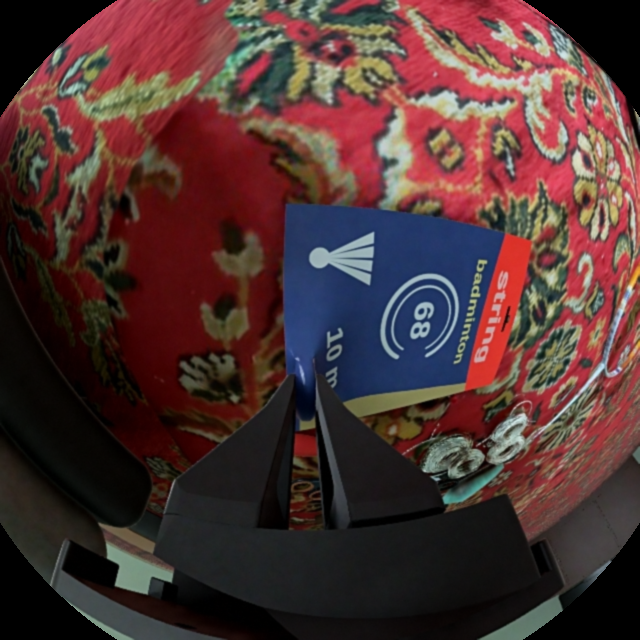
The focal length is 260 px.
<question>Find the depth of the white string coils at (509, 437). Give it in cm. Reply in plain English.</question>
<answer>21.5 centimeters.</answer>
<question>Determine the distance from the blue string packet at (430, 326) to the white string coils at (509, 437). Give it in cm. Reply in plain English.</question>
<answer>20.2 centimeters or so.</answer>
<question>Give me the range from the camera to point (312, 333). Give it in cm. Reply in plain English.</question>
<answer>The depth is 11.7 centimeters.</answer>
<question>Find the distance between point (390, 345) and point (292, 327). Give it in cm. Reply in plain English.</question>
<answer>They're about 6.2 centimeters apart.</answer>
